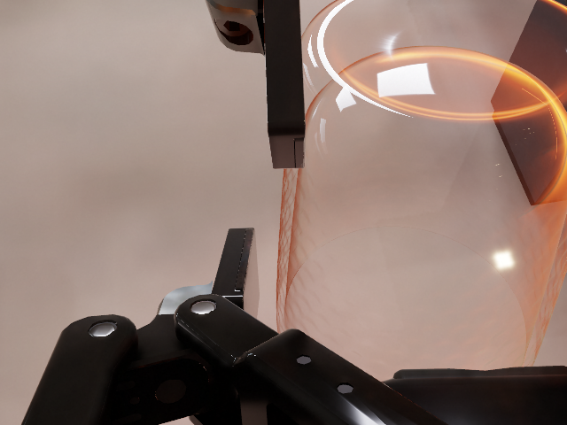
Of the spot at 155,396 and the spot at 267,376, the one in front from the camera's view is the spot at 267,376.
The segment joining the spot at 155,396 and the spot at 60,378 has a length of 21 mm.
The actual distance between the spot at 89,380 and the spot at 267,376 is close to 30 mm.
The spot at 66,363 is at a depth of 99 mm.
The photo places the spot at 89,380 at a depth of 95 mm.
